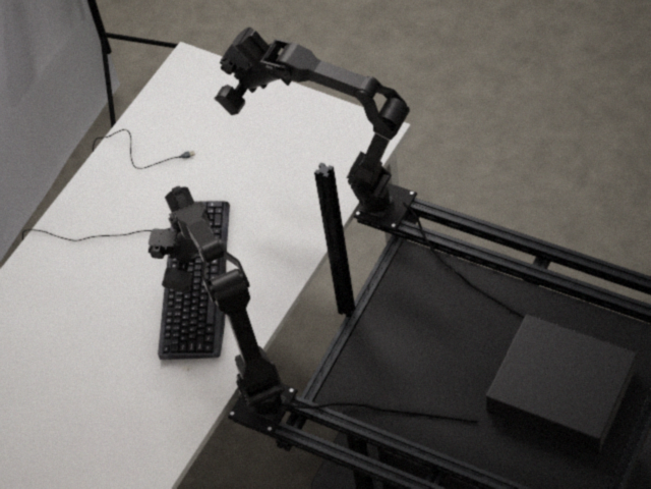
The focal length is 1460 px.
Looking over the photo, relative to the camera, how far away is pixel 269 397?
3.164m

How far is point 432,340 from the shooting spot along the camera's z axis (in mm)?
3320

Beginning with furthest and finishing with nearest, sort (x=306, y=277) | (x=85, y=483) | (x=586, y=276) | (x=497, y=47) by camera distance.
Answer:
(x=497, y=47)
(x=586, y=276)
(x=306, y=277)
(x=85, y=483)

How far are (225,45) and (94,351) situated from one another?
5.968ft

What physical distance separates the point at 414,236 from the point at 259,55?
1.940 ft

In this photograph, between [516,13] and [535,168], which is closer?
[535,168]

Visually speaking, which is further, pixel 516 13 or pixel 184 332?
pixel 516 13

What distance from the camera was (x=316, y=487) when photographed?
12.255 feet

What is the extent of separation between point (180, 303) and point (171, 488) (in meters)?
0.463

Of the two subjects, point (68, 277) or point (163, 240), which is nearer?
point (163, 240)

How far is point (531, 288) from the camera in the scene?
337.4 cm

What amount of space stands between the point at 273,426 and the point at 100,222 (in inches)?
29.37

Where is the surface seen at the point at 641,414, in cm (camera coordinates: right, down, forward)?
(68.4, 36.7, 316.7)

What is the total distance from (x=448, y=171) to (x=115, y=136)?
1.203 meters

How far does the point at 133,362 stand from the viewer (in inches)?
131.95

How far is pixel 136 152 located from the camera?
3715mm

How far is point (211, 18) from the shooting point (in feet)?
16.453

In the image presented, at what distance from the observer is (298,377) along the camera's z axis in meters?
4.156

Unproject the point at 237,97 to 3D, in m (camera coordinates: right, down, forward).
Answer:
(-0.198, -0.331, 3.296)

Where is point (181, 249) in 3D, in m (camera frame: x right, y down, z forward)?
(-0.320, 0.010, 3.254)

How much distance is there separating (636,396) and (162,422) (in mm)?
1044

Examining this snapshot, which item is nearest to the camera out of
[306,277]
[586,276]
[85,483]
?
[85,483]

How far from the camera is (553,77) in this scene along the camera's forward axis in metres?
4.707
